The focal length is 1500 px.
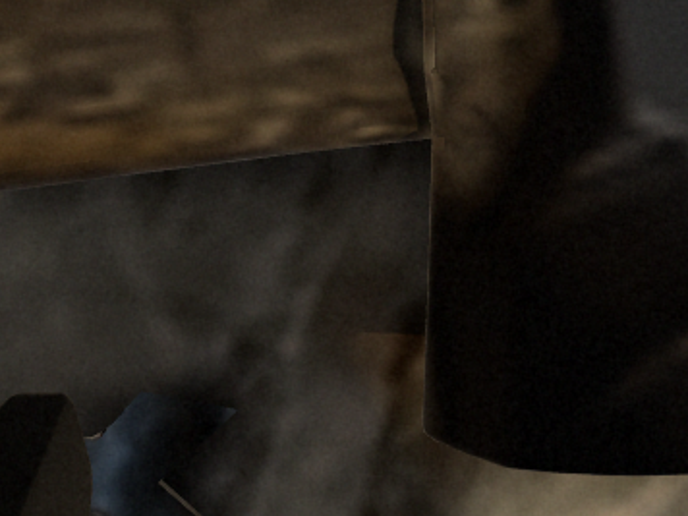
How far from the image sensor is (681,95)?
0.443 ft

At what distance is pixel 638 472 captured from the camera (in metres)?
0.14

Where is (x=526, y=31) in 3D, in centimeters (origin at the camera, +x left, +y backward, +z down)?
(-1.7, -13.7, -2.1)

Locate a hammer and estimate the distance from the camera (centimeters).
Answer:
(613,82), 13.6 centimeters

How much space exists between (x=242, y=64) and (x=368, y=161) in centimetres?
4.0

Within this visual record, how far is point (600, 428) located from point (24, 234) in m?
0.08

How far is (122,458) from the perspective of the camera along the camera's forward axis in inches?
7.28

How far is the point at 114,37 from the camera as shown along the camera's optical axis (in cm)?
14.9

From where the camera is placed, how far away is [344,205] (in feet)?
0.61

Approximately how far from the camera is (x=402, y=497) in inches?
7.35

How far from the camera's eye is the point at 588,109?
137mm

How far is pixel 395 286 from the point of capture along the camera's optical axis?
7.35 inches

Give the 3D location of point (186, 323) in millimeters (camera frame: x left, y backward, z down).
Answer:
(19, -188, 8)
